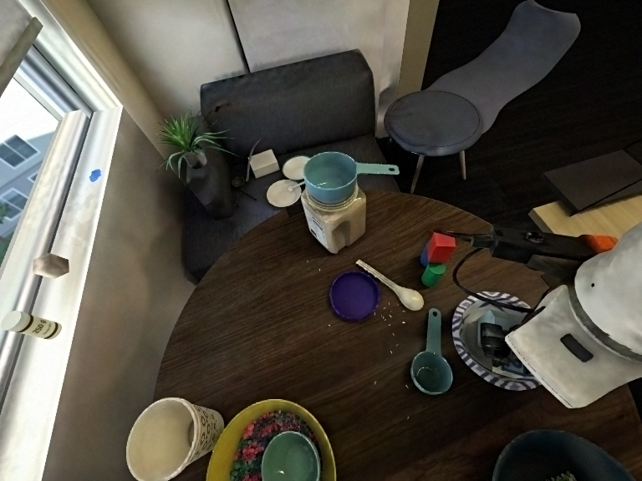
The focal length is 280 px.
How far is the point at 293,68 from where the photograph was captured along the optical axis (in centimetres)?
151.5

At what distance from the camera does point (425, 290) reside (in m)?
0.537

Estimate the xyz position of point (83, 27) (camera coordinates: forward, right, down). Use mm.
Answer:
(1169, -980, -877)

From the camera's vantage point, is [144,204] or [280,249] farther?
[144,204]

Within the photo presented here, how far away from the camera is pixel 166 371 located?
0.516 m

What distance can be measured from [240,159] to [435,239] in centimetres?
143.7

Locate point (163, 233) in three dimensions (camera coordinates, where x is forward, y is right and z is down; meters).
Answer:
(1.392, -0.773, -0.035)

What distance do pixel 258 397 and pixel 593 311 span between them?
1.504 feet

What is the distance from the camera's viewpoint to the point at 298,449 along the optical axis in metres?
0.408

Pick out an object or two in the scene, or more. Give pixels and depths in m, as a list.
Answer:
- white patterned cup [166, 427]: 0.418 m
- teal container [332, 185]: 0.520 m
- yellow bowl [227, 448]: 0.410 m
- chair [435, 108]: 1.651 m
- white block [264, 163]: 1.562 m

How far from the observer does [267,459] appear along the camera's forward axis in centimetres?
39.3

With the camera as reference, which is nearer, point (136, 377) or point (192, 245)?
point (136, 377)

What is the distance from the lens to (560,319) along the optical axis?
23.1 cm

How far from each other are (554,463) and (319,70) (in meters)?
1.668

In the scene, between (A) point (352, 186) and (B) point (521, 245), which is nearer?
(B) point (521, 245)

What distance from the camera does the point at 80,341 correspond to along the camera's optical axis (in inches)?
31.45

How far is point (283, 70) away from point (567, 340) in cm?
167.3

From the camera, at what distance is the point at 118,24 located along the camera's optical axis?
1333mm
